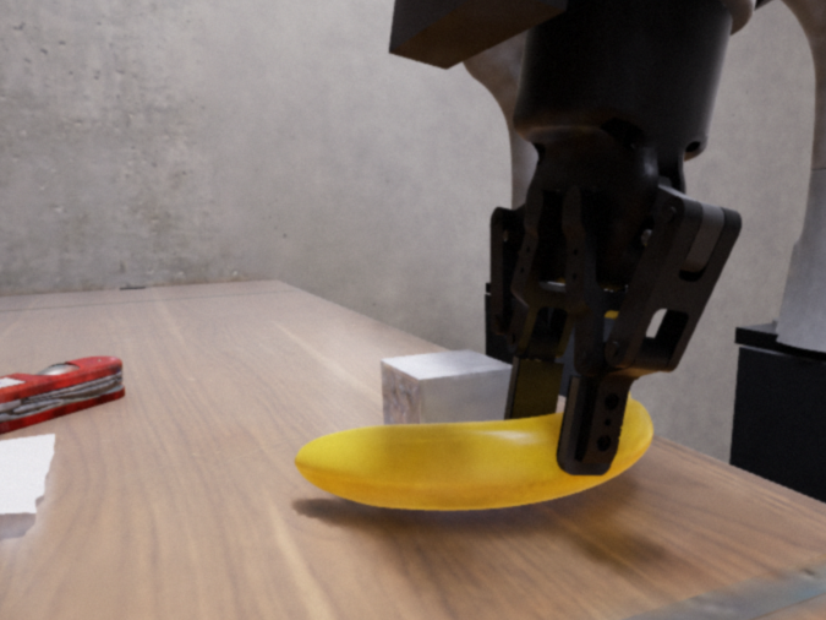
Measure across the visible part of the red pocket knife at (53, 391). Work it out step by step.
True span ≈ 3.5 cm
Edges: (48, 366), (59, 416)
Apparent span = sqrt((59 - 48)^2 + (416 - 366)^2) = 51 px
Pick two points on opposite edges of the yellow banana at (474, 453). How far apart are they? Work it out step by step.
True span ≈ 3.5 cm
Edges: (470, 421), (482, 509)
Apparent span = sqrt((482 - 470)^2 + (509 - 421)^2) = 89 px
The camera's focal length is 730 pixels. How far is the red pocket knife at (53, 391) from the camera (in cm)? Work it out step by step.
Depth = focal length * true span / apparent span = 730 * 3.5 / 51 = 50.1 cm
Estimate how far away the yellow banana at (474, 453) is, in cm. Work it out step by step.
Depth = focal length * true span / apparent span = 730 * 3.5 / 89 = 28.7 cm
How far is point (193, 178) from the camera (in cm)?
128.4
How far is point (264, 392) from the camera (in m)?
0.53
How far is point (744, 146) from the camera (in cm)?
177.2
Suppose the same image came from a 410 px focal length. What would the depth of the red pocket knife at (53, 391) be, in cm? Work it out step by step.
Depth = focal length * true span / apparent span = 410 * 3.5 / 51 = 28.1 cm
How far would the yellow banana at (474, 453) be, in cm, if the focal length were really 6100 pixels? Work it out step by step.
Depth = focal length * true span / apparent span = 6100 * 3.5 / 89 = 239.9 cm
